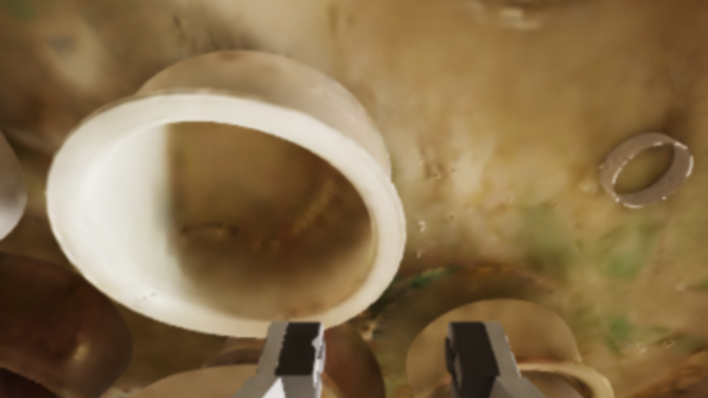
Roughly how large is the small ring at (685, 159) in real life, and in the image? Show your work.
Physical size: about 4.8 cm
Opposite edges: (617, 198), (675, 140)
Size in the image = sqrt((675 - 617)^2 + (198 - 140)^2) = 82 px
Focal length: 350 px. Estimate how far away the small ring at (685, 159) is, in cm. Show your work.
Depth = focal length * physical size / size in the image = 350 * 4.8 / 82 = 20.5 cm
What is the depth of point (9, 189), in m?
0.174
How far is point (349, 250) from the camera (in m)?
0.196
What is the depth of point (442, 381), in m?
0.218
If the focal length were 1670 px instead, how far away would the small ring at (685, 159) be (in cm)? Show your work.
Depth = focal length * physical size / size in the image = 1670 * 4.8 / 82 = 97.8 cm
